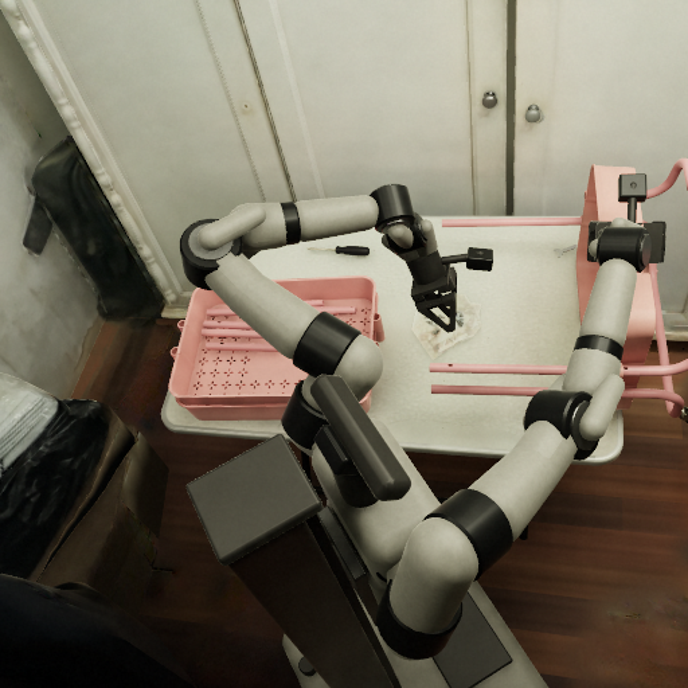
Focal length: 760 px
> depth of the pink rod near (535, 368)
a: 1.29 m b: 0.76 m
a
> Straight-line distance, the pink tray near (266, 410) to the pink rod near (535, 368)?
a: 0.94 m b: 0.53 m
b
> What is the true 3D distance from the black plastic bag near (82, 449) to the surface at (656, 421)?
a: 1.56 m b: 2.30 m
a
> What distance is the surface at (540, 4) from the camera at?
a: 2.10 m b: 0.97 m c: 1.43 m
c
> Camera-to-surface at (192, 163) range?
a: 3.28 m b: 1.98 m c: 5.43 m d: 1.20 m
b
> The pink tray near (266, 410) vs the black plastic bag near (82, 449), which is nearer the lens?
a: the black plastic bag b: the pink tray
b
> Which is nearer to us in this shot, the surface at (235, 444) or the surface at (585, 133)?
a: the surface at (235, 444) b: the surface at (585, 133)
b
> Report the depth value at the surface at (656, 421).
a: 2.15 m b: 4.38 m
a
